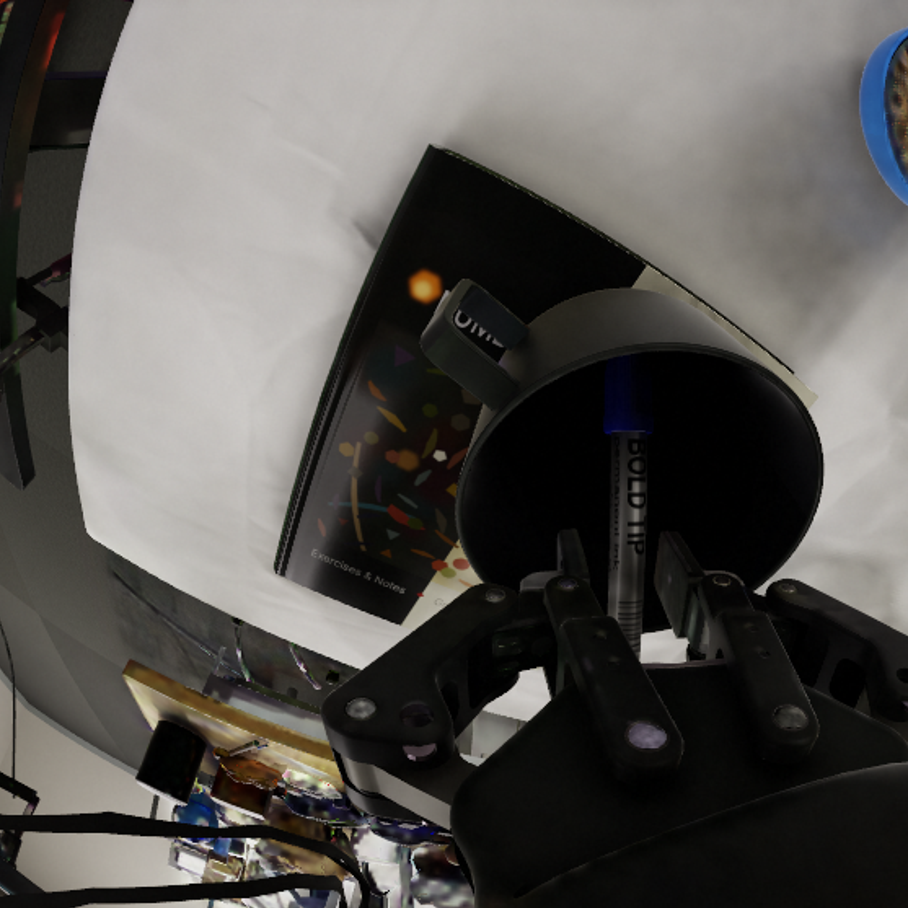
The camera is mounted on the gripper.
> How far must I translate sideways so my jaws align with the pen located at (631, 426) (centimetres)?
right by 0.8cm
> What horizontal-and-vertical displacement aligns the gripper with pixel (620, 7) (centimetres)?
right by 0.8cm, then up by 22.4cm
> left/right distance from the fingertips to pixel (222, 13)
Give it in centimetres.
left by 17.5cm
> Where is pixel (269, 0) relative to my fingertips, in my own frame (centimetres)?
left by 14.8cm, then up by 24.6cm, then forward by 2.3cm
> Advance the TCP 1cm along its approach direction: would it remain short of the pen located at (631, 426)?
yes
> Robot, how far up or down in your own frame do you need to shift to line up with the pen located at (631, 426) (centimetres)?
up by 4.2cm
